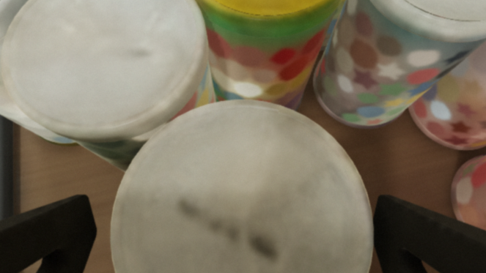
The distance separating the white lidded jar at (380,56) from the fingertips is 9.3 cm.
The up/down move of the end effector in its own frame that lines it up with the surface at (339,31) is 4.3 cm up.
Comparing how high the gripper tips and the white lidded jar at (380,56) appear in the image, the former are lower.
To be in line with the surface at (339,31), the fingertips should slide 5.0 cm right.
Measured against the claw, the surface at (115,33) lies left.
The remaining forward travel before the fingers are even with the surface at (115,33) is 2.7 cm.
